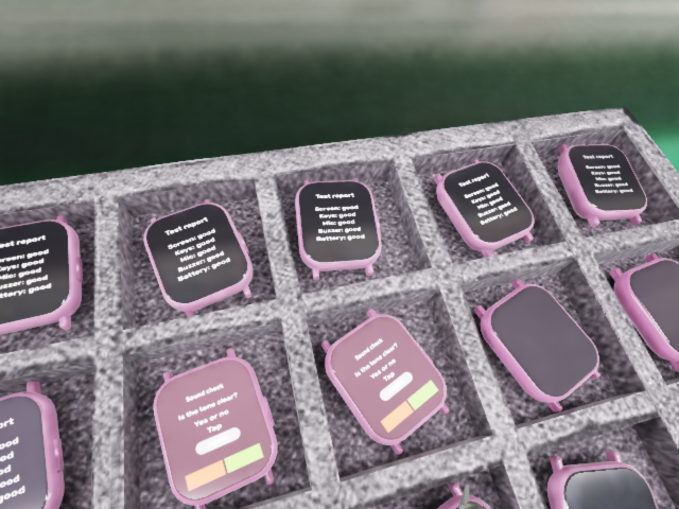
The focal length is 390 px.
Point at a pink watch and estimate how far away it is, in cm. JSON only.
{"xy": [215, 397], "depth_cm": 14.4}
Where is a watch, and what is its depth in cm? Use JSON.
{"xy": [601, 170], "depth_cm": 20.9}
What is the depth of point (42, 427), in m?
0.132
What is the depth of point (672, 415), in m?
0.155
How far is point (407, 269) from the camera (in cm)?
18.9
